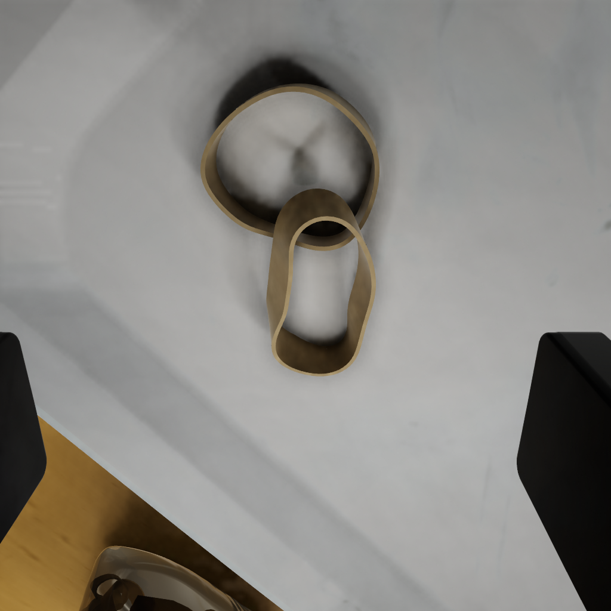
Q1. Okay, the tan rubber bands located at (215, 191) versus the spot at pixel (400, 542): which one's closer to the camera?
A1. the tan rubber bands located at (215, 191)

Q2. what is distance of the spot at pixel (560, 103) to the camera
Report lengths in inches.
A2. 5.3 inches

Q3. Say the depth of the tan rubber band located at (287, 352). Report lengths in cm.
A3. 15.2 centimetres

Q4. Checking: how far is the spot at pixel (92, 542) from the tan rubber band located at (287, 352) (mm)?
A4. 324 millimetres

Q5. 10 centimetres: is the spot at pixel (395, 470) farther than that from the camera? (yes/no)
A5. yes

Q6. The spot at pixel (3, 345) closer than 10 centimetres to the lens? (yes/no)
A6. yes

